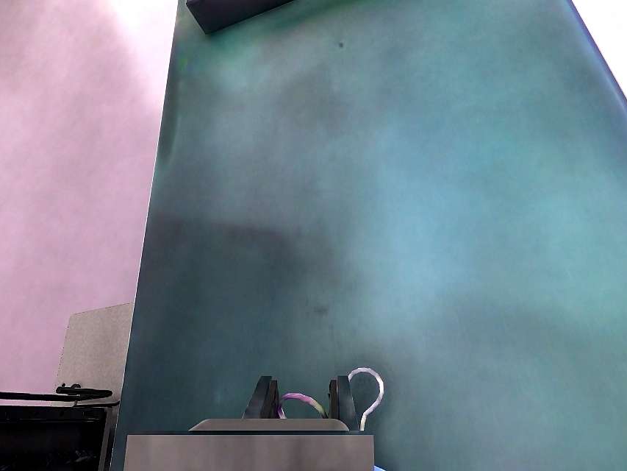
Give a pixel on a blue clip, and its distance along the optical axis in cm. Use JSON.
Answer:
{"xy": [312, 400], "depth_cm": 12.5}

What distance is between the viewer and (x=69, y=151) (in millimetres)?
1680

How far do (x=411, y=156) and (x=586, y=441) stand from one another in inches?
6.04

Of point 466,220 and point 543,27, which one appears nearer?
point 466,220

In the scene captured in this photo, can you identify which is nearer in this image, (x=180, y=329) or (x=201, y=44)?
(x=180, y=329)

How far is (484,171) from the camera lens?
20.3 centimetres

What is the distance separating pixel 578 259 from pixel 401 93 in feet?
0.453

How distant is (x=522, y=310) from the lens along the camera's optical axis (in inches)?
6.73

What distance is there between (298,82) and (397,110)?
80mm

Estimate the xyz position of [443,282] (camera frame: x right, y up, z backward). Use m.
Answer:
(0.063, -0.023, -0.188)

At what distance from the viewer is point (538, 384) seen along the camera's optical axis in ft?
0.519

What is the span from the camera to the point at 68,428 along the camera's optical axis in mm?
643

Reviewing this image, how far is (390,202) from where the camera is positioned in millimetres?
215

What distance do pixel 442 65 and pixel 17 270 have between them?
1720 mm

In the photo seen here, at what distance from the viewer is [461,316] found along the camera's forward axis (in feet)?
0.587

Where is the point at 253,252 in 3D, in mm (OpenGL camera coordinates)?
(-35, -10, -234)

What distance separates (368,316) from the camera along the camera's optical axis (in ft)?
0.638

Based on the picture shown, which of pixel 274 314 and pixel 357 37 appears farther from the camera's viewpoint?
pixel 357 37
